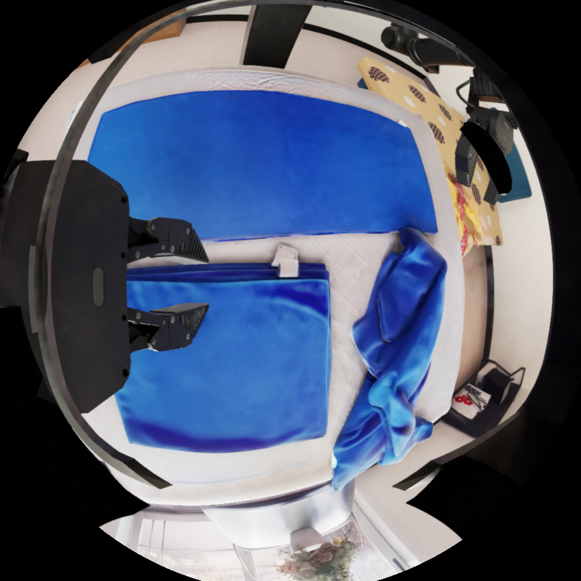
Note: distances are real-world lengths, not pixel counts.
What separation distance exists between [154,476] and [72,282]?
0.065m

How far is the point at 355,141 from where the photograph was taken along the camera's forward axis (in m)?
0.319

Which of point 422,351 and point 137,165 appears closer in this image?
point 137,165

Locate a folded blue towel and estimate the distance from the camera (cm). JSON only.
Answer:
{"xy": [217, 277], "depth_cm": 25.6}

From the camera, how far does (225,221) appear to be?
0.872 feet

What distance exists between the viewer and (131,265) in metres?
0.233

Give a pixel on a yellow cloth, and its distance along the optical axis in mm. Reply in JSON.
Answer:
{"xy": [471, 210], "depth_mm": 774}

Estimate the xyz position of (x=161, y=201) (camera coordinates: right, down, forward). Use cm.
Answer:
(-17.9, -12.3, 23.6)

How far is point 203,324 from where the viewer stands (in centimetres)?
24.8

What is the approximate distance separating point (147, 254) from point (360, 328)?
1.050 ft

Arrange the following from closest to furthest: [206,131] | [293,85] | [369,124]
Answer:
[206,131] → [293,85] → [369,124]

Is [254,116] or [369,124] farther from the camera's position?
[369,124]

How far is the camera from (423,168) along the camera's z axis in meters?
0.375

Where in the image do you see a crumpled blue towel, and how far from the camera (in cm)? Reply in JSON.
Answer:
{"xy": [416, 319], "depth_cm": 31.1}

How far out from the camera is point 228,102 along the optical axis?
0.244 meters

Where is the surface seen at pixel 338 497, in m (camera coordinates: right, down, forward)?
(0.139, 0.593, 0.382)

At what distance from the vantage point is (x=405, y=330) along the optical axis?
0.319m

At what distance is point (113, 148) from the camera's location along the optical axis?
0.199 metres

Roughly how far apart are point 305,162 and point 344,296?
0.224 meters

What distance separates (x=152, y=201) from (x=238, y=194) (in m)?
0.126

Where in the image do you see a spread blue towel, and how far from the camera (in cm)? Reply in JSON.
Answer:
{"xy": [240, 169], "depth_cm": 26.5}
